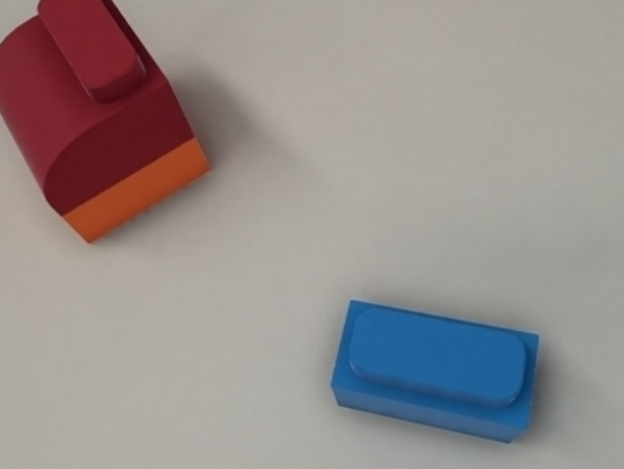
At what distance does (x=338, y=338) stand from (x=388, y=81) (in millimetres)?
60

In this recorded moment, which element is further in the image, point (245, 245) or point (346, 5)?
point (346, 5)

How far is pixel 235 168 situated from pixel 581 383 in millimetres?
81

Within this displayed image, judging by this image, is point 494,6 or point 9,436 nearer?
point 9,436

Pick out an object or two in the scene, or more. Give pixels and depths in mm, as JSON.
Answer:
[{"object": "red block", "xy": [80, 130], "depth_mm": 114}]

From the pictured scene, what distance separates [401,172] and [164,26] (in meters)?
0.072

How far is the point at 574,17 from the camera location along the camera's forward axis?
14.9 centimetres

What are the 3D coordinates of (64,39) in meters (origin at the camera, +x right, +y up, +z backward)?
(-0.044, 0.034, -0.117)

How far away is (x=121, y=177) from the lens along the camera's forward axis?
0.128 m

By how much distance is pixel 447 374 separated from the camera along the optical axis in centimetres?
9.7

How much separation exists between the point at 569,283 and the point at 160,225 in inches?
3.27

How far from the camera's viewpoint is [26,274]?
0.136 m

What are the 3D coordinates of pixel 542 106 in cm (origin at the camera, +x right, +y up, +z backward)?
(4.8, 2.7, -14.0)

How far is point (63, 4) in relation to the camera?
121 mm

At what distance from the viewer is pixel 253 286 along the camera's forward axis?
0.129m

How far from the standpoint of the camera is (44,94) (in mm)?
119

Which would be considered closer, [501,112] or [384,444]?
[384,444]

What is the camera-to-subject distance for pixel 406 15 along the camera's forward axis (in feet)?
0.508
